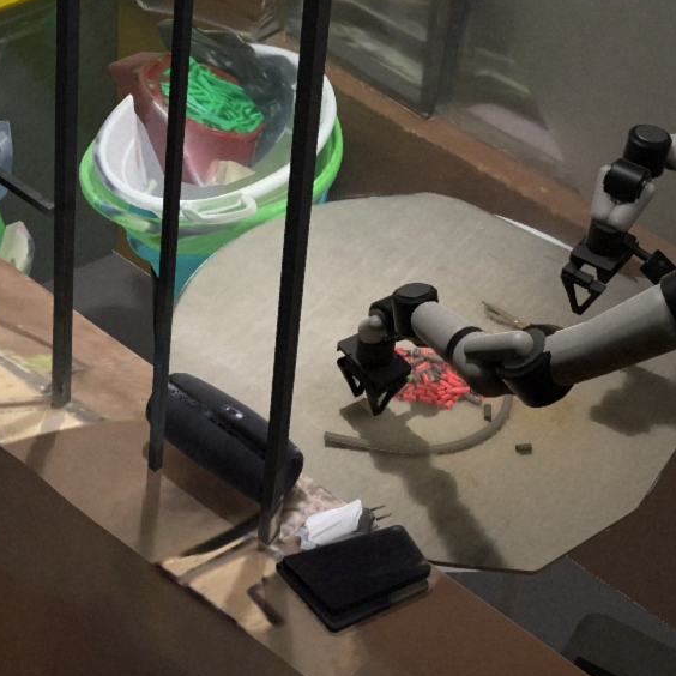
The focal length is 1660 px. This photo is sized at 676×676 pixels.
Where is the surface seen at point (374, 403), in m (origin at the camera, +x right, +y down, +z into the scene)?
(0.054, 0.096, 2.427)

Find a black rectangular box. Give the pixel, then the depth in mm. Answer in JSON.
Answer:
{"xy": [333, 565], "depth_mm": 2051}

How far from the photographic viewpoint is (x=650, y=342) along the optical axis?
1937 mm

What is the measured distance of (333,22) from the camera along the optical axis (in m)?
3.074

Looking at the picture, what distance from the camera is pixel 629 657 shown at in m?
2.855

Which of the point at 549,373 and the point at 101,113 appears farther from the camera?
the point at 101,113

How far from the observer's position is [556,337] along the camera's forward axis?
6.580ft

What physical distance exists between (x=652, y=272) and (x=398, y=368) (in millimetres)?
390

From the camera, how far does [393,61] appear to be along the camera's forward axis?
9.907 ft

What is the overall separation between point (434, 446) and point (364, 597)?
0.457 m

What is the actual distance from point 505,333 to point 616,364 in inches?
5.73

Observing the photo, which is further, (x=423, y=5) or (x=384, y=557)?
(x=423, y=5)

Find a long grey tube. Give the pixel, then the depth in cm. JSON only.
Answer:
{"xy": [404, 448], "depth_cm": 242.5}

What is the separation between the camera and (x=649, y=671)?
283.6cm

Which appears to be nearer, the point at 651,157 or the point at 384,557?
the point at 384,557

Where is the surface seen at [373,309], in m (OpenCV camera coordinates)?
(0.050, -0.039, 2.321)

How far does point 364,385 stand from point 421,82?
31.56 inches

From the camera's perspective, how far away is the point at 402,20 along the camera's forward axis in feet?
9.717

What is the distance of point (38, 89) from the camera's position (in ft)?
11.138
